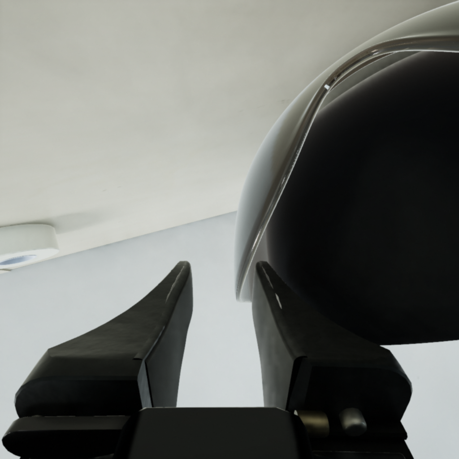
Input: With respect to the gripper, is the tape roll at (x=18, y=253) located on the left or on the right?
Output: Left.
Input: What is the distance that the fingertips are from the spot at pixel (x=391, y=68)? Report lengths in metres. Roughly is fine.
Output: 0.13 m.
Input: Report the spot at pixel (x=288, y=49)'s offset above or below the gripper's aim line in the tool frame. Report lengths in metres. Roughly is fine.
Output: Up 0.10 m.
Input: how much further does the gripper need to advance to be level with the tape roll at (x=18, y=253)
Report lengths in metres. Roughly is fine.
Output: 0.11 m.
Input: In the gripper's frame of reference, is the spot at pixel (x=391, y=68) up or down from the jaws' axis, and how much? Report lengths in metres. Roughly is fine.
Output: Up 0.09 m.
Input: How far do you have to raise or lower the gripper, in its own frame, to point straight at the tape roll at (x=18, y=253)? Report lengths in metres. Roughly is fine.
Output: Down 0.05 m.
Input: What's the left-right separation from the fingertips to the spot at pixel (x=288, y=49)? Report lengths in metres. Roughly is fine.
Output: Right 0.03 m.
